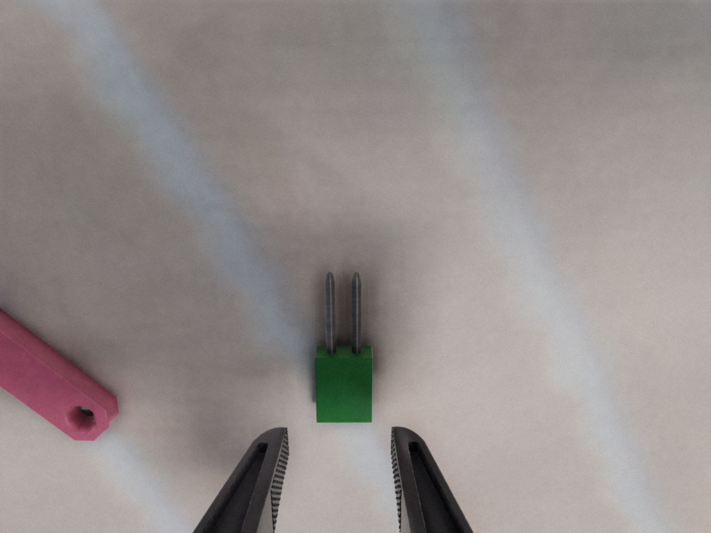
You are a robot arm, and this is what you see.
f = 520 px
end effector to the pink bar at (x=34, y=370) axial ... 2.1 centimeters
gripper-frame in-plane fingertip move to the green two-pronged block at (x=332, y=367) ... left: 0.3 centimeters; up: 1.2 centimeters
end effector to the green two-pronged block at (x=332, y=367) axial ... 2.1 centimeters
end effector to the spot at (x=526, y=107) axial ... 3.1 centimeters
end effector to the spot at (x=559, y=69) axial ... 3.1 centimeters
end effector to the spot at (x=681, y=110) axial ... 3.3 centimeters
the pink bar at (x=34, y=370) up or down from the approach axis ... up
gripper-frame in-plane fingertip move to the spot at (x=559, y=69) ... right: 6.0 centimeters; up: 9.9 centimeters
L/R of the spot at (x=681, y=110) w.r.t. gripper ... right
